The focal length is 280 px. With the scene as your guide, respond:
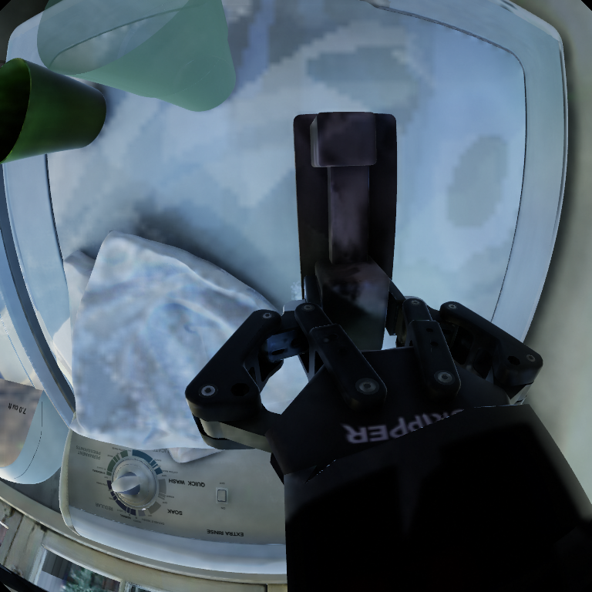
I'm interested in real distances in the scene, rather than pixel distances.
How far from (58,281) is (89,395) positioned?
0.148 m

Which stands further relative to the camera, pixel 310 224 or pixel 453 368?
pixel 310 224

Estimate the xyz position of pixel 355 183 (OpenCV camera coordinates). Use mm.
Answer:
(31, -58, 136)

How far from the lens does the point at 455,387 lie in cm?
7.3

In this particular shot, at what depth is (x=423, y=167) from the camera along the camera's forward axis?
0.697 feet

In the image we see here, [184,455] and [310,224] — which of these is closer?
[310,224]

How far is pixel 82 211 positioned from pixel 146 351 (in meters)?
0.154

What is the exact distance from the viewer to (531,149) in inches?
8.11

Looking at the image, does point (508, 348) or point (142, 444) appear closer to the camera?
point (508, 348)

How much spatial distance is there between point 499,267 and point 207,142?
1.062ft

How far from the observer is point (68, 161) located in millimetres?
193

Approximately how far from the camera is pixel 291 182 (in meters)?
0.215

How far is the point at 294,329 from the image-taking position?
12.3 centimetres

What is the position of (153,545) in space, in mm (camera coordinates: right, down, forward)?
(-185, 323, 231)

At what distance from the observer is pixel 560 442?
251mm

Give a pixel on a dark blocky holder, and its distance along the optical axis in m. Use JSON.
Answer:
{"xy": [348, 143], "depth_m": 0.108}

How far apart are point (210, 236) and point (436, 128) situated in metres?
0.221

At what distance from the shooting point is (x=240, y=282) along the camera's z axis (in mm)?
245
